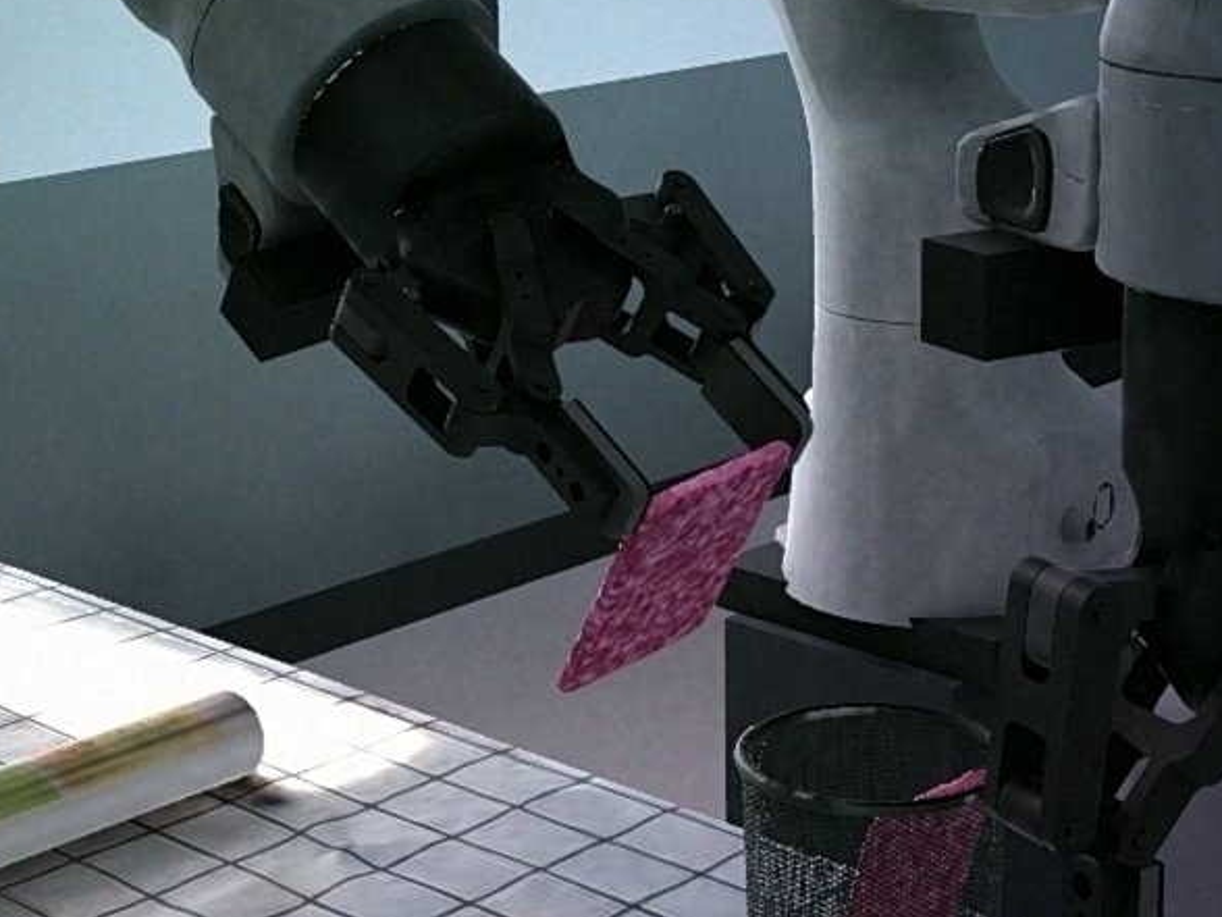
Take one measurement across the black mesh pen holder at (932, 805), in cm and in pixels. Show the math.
Actual size ≈ 8.2 cm
Opposite edges: (744, 833), (1003, 833)
Apparent size = 1003 - 744 = 259 px
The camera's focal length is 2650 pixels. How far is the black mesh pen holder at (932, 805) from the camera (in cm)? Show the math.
Depth = focal length × actual size / apparent size = 2650 × 8.2 / 259 = 83.9 cm
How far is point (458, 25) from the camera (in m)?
0.822
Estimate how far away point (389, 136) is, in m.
0.796
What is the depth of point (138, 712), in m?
1.193
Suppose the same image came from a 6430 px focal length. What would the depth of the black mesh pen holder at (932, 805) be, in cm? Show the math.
Depth = focal length × actual size / apparent size = 6430 × 8.2 / 259 = 203.6 cm
